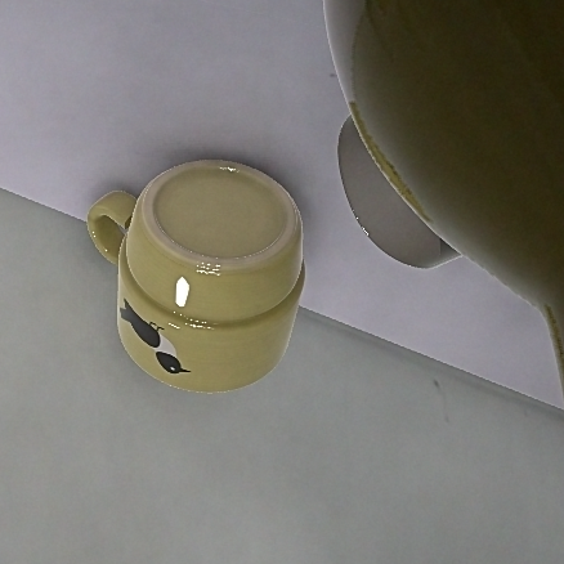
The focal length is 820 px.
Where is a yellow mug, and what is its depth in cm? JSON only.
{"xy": [201, 254], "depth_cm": 33.1}
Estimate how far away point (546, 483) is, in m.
0.574
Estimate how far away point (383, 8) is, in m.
0.097
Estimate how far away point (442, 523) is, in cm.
50.3
